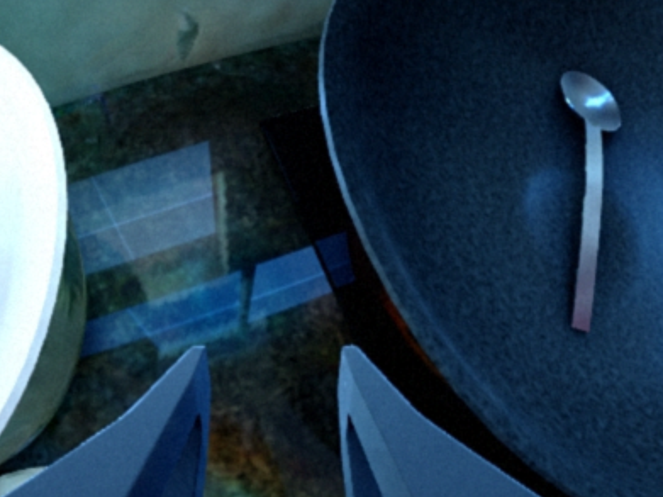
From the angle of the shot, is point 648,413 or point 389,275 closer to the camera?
point 389,275

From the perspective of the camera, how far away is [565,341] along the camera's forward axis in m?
0.25

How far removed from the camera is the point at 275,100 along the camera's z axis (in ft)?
1.25

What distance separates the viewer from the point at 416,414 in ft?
0.25

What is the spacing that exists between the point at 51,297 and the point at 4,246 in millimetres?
30

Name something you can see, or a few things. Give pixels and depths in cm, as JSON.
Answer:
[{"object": "steel ladle", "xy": [602, 111], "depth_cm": 33.1}]

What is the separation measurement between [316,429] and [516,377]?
136 millimetres

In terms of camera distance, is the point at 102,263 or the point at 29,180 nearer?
the point at 29,180

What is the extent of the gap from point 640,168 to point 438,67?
0.17m

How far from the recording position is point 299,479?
0.950ft

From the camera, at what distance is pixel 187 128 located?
359 mm

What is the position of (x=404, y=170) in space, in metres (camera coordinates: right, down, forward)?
(0.037, -0.039, 0.253)

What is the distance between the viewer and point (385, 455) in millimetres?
67

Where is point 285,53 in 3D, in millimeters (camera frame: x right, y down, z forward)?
(-36, -161, 401)

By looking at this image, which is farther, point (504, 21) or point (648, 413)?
point (504, 21)

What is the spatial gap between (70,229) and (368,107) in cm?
17.6

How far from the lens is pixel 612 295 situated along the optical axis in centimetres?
28.4

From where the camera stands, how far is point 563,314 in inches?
10.49
